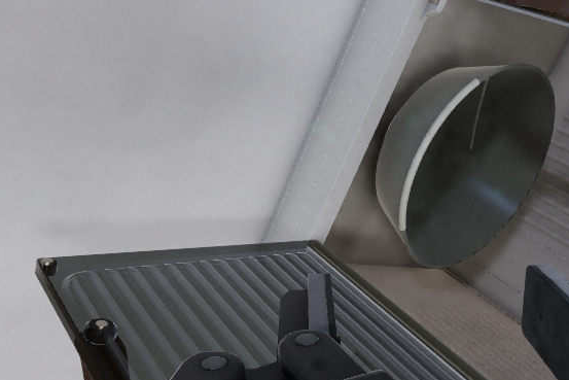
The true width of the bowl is 16.3cm.
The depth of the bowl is 50.5cm.
